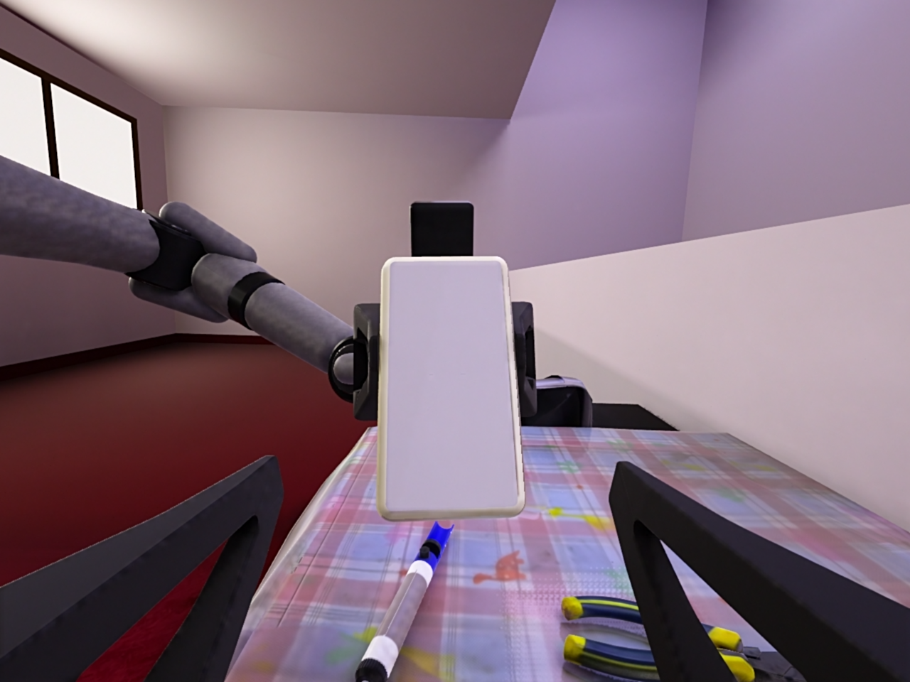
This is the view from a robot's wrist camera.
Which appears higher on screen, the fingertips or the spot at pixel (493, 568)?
the fingertips
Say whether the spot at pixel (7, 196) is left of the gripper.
yes
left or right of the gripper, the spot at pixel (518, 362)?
right
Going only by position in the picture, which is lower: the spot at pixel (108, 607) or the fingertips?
the spot at pixel (108, 607)
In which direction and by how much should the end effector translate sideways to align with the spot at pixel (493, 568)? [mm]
right by 37 millimetres
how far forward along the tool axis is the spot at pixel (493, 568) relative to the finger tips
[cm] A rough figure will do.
17 centimetres
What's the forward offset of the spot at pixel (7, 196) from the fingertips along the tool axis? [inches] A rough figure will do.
9 inches
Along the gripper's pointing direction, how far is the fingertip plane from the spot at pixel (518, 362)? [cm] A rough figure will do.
7 centimetres
